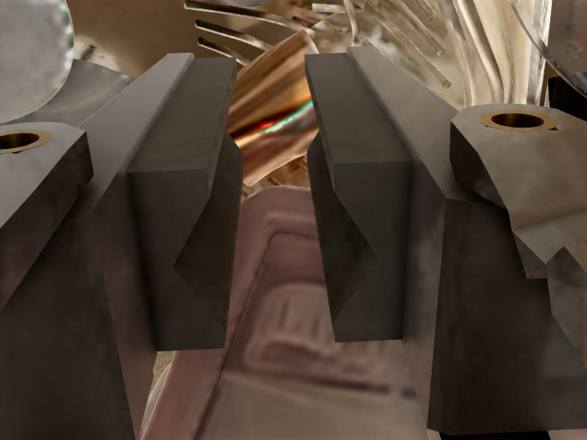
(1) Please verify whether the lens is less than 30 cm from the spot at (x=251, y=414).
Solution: yes
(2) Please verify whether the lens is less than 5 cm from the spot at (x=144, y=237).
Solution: no
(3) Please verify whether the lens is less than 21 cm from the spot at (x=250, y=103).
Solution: yes
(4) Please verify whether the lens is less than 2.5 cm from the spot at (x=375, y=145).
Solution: no
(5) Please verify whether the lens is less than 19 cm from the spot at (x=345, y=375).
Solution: yes
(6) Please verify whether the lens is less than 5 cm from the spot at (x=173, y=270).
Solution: no
